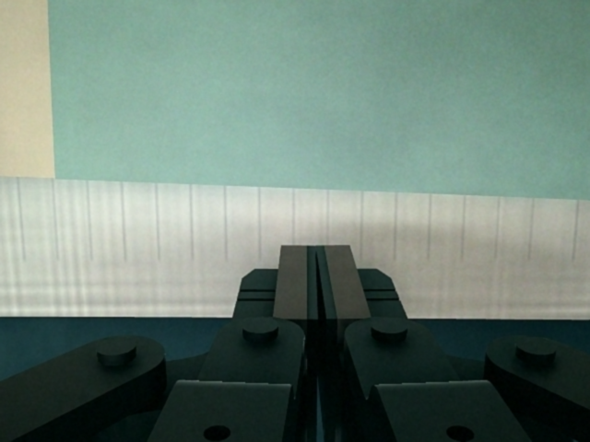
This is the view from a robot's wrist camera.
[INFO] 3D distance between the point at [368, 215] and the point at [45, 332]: 8cm.
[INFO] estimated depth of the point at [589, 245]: 16cm.
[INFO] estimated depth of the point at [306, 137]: 15cm.
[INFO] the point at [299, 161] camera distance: 15cm.
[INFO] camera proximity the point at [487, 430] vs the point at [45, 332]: The point at [487, 430].
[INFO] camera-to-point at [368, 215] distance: 16cm.
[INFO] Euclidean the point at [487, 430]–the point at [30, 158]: 12cm.
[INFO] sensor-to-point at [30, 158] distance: 15cm.
